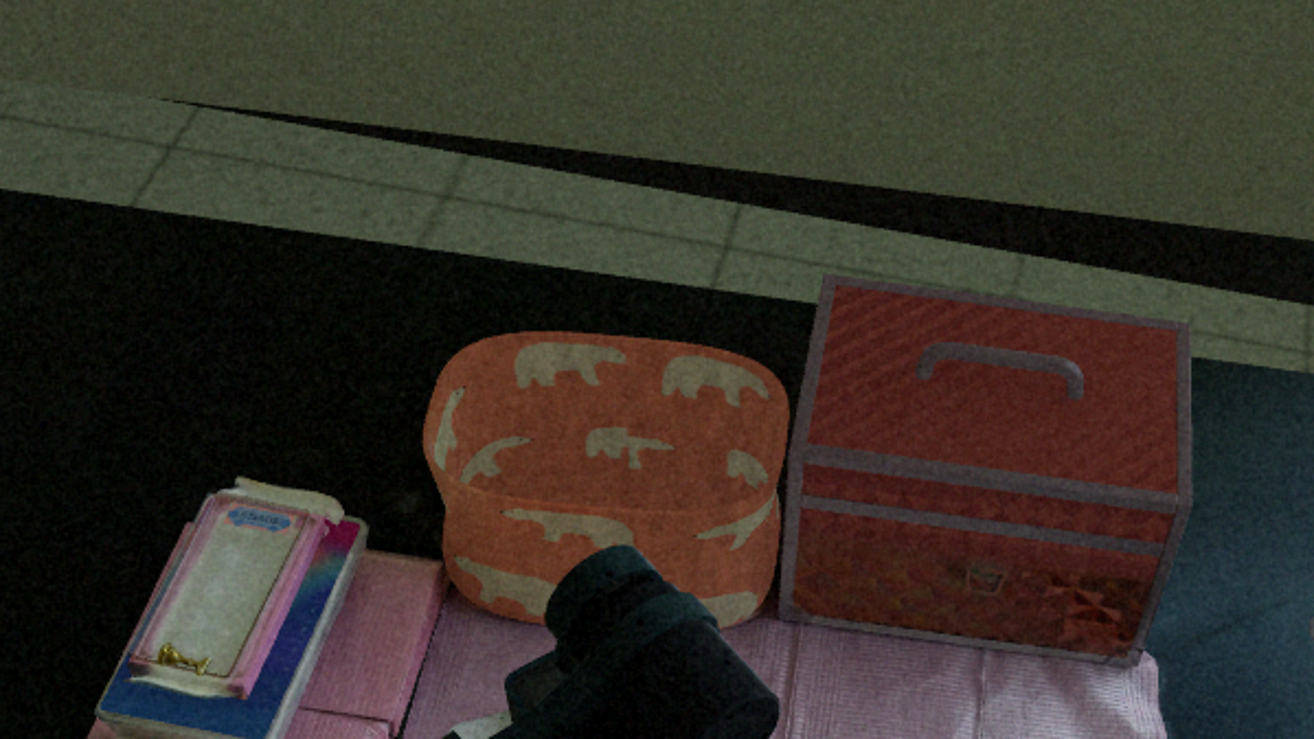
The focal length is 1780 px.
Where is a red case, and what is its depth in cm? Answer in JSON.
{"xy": [893, 470], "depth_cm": 100.2}
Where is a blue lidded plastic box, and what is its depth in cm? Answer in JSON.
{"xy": [259, 718], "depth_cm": 98.1}
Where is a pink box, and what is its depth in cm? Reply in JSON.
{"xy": [303, 558], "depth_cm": 103.8}
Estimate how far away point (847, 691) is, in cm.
109.0
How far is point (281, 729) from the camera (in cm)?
99.0
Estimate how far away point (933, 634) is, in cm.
111.3
